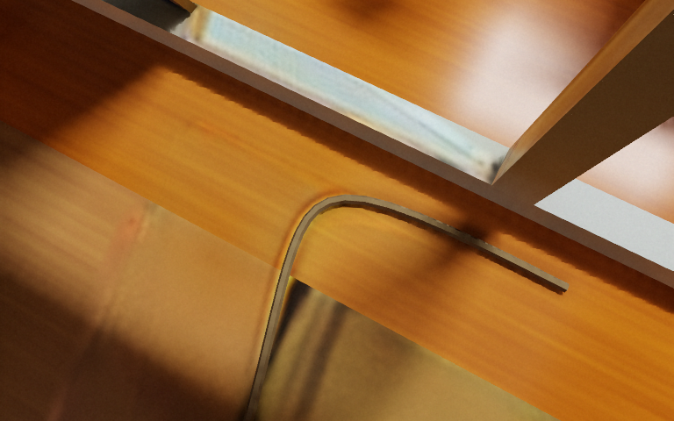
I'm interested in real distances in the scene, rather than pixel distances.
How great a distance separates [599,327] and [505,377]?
2.48 inches

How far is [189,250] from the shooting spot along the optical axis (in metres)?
0.321

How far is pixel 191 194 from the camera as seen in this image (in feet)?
1.079

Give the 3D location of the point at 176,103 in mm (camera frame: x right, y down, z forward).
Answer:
(-107, -72, 343)

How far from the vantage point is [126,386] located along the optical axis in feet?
1.004

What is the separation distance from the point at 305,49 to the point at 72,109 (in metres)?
0.162

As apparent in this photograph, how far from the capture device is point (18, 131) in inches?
13.51

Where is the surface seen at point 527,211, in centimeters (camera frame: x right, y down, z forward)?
(11.4, 0.1, 30.6)

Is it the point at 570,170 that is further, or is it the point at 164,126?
the point at 164,126

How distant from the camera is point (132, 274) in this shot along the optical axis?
32.0 centimetres

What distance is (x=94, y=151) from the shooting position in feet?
1.109

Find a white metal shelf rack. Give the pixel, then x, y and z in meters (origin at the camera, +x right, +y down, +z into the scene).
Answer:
[546,168], at (0.098, -0.019, 0.240)

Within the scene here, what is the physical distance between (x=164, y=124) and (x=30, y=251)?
0.381 ft

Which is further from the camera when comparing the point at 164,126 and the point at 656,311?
the point at 164,126

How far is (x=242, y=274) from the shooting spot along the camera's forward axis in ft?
1.040

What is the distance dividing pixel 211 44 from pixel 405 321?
0.209 metres

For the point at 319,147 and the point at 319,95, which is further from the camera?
the point at 319,147

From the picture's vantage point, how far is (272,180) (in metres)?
0.329
